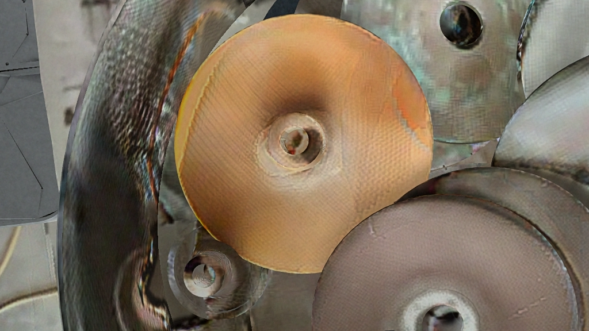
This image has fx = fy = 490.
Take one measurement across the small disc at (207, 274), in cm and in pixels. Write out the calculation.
True size ≈ 4.3 cm
Edges: (170, 249), (252, 306)
Size in pixels = √((252 − 170)² + (306 − 249)²) = 100 px
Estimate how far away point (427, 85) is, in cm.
20.6
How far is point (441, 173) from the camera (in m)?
0.210
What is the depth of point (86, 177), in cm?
14.7
